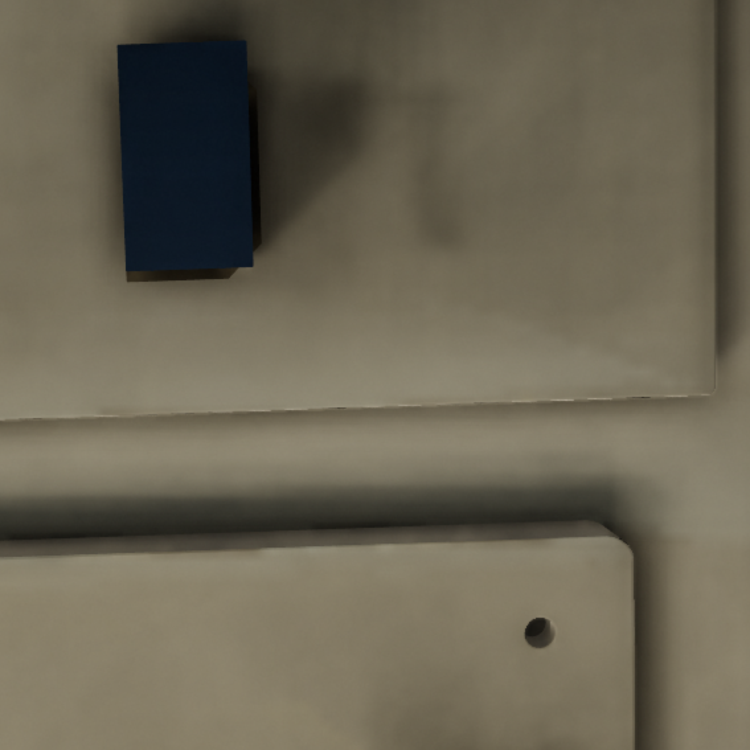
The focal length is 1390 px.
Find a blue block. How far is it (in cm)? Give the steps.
Pixel: (171, 122)
Edges: (181, 42), (189, 269)
Size in the image = sqrt((189 - 181)^2 + (269 - 42)^2) = 227 px
True size ≈ 2.1 cm
Depth = focal length * true size / size in the image = 1390 * 2.1 / 227 = 12.9 cm
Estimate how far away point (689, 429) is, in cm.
15.7
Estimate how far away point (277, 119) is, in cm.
14.5
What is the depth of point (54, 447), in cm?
15.7
